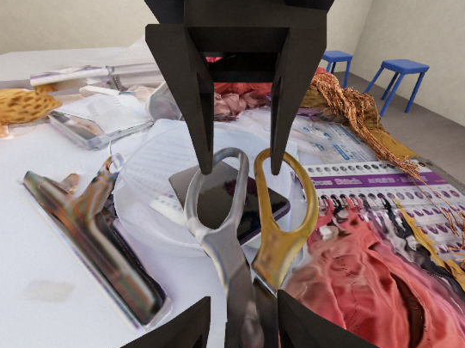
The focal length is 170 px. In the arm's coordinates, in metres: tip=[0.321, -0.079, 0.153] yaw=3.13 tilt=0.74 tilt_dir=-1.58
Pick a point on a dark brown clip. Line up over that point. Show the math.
Dark brown clip: at (97, 246)
Spot straight below the gripper: (247, 322)
Offset right in the picture: about -0.158 m
Offset up in the picture: about 0.057 m
Picture right, in the arm's axes = (cos(yaw), sin(yaw)) = (cos(3.13), sin(3.13)) = (-1.000, 0.012)
Picture up, in the arm's axes = (-sin(yaw), cos(yaw)) = (-0.012, -1.000)
Move = offset right * picture right + offset up * picture up = -0.158 * (-1.000, 0.012) + 0.057 * (-0.012, -1.000) = (0.157, -0.059) m
Goal = tip + move = (0.321, -0.079) + (0.157, -0.059) = (0.478, -0.138) m
Distance to move = sqrt(0.157^2 + (-0.059)^2) = 0.168 m
Lined up before moving (within 0.02 m)? 0.168 >= 0.02, so no
